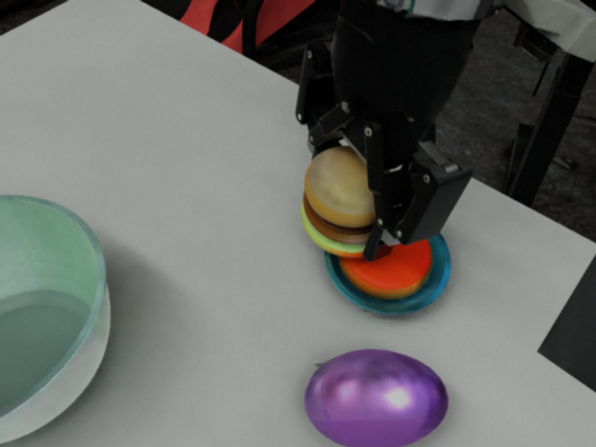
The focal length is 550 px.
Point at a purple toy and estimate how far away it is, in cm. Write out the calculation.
Position in the image: (336, 397)
Edge pixels: (303, 400), (448, 400)
Span in the image = 448 - 303 = 145 px
True span ≈ 8.7 cm
Depth = focal length * true span / span in the image = 550 * 8.7 / 145 = 33.0 cm
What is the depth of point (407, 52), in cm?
26.5
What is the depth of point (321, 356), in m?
0.380
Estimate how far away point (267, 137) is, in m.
0.501
